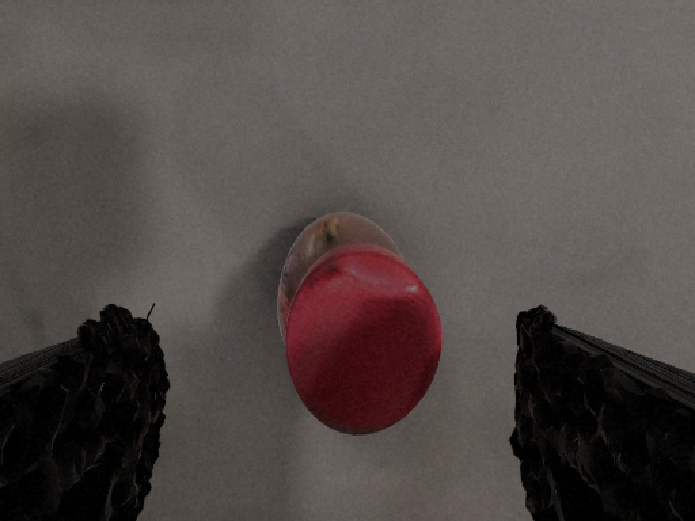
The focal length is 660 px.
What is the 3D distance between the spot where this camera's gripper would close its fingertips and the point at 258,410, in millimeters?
88

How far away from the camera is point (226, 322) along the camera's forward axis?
0.170m

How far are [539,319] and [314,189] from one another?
0.298 feet

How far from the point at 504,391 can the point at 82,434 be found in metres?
0.127

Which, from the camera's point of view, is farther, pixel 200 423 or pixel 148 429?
pixel 200 423

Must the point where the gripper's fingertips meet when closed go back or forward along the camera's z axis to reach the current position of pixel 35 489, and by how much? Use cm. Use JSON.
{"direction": "back", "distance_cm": 3.5}

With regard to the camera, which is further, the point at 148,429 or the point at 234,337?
the point at 234,337

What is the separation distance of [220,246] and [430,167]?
0.056 metres

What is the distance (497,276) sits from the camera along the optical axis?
0.168m

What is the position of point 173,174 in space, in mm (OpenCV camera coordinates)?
(-43, -21, 163)

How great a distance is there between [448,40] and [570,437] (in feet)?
0.367

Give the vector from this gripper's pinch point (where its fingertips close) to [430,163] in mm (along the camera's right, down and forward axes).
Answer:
(22, -38, 69)

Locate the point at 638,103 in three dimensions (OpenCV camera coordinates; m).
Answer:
(0.070, -0.038, 0.160)

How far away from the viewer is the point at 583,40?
15.7 centimetres

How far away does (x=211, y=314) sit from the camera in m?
0.169

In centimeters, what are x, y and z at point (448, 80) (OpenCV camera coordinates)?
(2.4, -4.3, 15.9)

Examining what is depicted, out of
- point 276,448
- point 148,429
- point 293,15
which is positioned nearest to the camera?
point 148,429

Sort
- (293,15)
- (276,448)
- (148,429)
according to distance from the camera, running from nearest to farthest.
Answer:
(148,429) → (293,15) → (276,448)

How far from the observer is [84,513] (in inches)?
2.83

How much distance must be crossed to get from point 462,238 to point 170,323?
0.077 meters

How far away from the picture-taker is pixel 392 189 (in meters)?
0.164

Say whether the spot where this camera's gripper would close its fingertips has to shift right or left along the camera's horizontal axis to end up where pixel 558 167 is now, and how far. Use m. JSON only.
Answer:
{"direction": "right", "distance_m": 0.053}

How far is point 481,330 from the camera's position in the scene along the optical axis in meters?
0.171

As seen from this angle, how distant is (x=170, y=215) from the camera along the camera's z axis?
164mm

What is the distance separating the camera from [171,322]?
0.557 ft

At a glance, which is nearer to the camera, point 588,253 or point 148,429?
point 148,429

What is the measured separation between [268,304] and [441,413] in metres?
0.054
